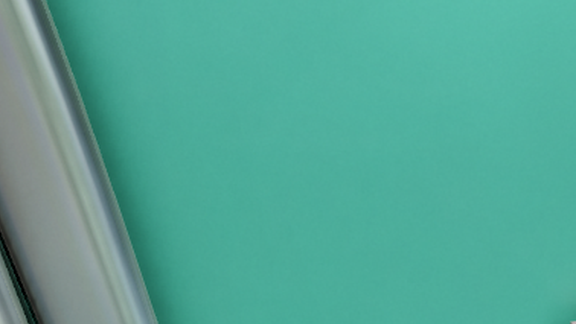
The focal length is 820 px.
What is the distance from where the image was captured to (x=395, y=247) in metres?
0.21

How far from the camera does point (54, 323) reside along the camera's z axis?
202mm

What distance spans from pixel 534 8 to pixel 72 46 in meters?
0.11

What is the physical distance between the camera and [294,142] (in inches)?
7.90

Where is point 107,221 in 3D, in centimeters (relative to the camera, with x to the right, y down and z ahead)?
(-4.3, 1.4, 19.3)

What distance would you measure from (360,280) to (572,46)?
7.9 cm

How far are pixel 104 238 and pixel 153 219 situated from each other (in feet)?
0.06

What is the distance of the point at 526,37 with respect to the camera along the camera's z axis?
19.1 cm

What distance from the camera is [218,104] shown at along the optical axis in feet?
0.65

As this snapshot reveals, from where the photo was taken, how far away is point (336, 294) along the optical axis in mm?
219

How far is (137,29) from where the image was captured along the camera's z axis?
189 mm

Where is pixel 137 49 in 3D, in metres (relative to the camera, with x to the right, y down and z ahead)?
(-0.035, -0.026, 0.191)

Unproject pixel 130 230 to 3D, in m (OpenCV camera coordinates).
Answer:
(-0.041, 0.018, 0.210)

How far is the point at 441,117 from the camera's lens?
198 mm

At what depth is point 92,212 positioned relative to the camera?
0.19 m

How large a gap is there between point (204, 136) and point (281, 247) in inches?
1.44
